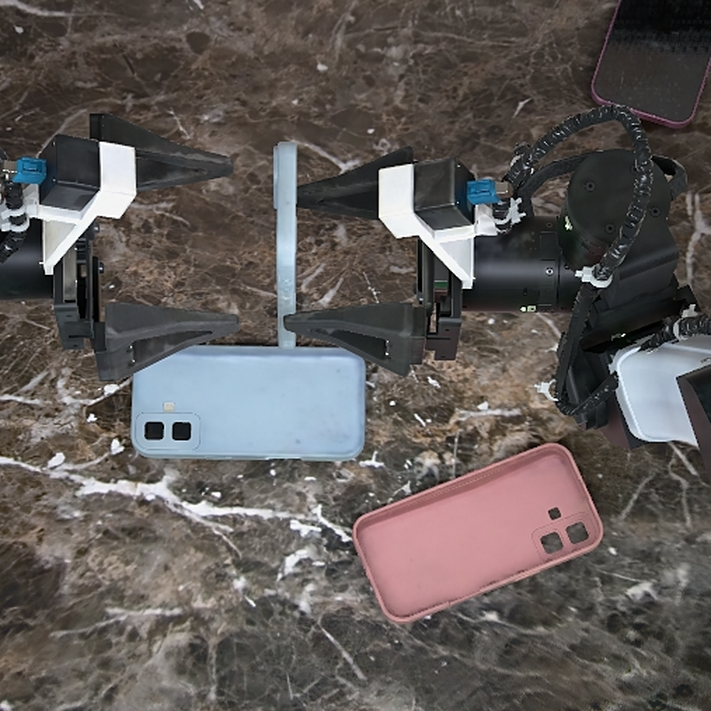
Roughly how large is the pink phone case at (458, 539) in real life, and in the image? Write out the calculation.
Physical size ≈ 15.1 cm
Endpoints: (367, 576), (587, 489)
Size in pixels = √((587 - 367)² + (576 - 489)²) = 237 px
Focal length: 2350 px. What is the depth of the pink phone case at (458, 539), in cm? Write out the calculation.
Distance from the camera = focal length · physical size / size in pixels = 2350 · 15.1 / 237 = 149.7 cm
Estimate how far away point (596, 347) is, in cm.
133.1
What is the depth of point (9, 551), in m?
1.489
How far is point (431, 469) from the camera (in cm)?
150.5
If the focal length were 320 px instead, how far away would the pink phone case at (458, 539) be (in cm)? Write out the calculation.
Distance from the camera = focal length · physical size / size in pixels = 320 · 15.1 / 237 = 20.4 cm
